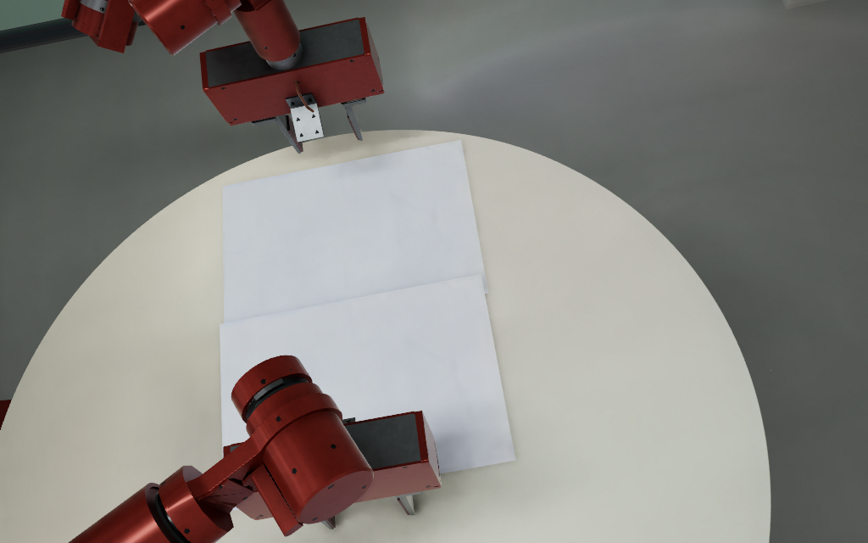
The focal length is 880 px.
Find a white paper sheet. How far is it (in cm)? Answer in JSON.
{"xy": [380, 227], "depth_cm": 99.5}
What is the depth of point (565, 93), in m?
1.910
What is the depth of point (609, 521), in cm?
81.0
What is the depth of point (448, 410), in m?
0.880
